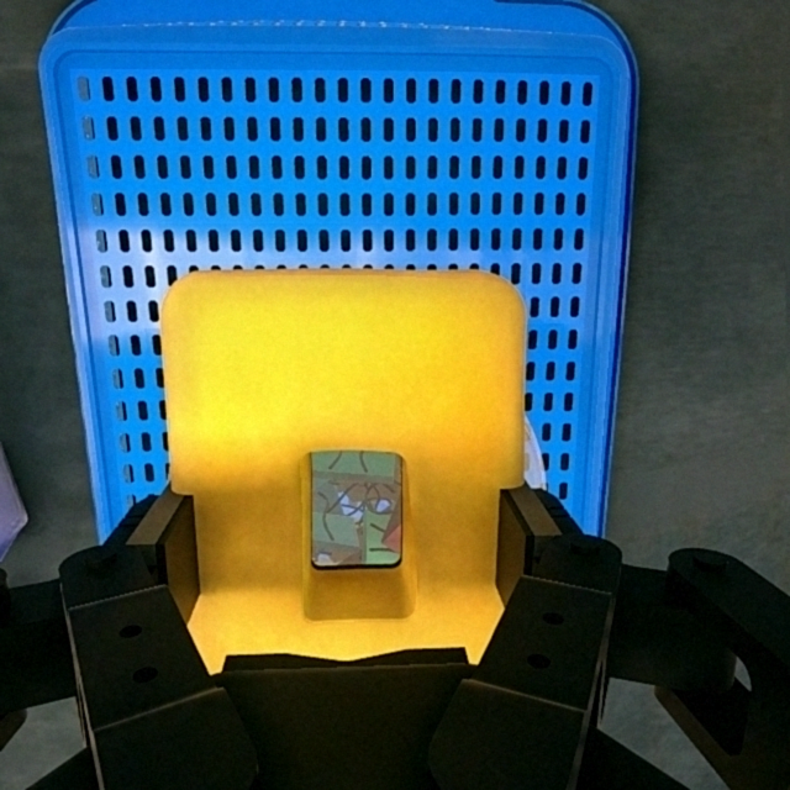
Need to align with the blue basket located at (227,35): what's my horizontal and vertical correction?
3.7 cm to the left, 12.2 cm up
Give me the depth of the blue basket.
around 21.5 cm
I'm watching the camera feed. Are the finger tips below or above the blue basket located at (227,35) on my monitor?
below
